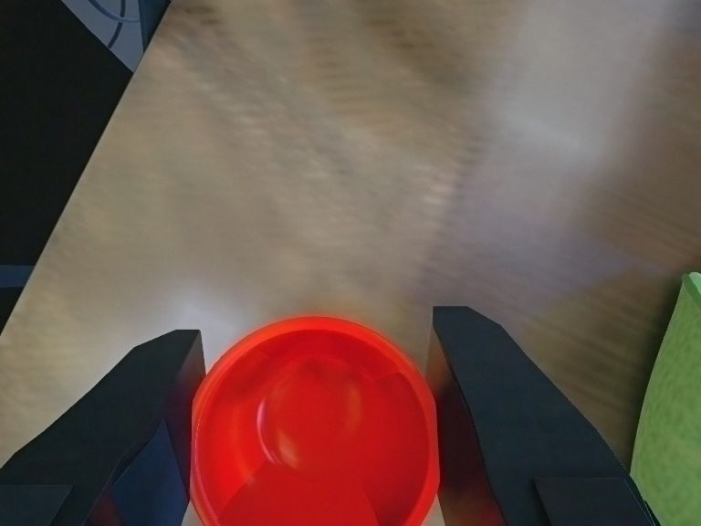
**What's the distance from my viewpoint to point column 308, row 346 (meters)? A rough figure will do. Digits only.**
0.10

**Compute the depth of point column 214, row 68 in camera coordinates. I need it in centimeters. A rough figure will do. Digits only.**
14

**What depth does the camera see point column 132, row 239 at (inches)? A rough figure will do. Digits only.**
5

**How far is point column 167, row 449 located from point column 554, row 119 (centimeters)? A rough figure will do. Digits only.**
14

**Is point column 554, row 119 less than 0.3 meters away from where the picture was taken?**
yes

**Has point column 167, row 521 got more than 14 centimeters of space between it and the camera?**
no

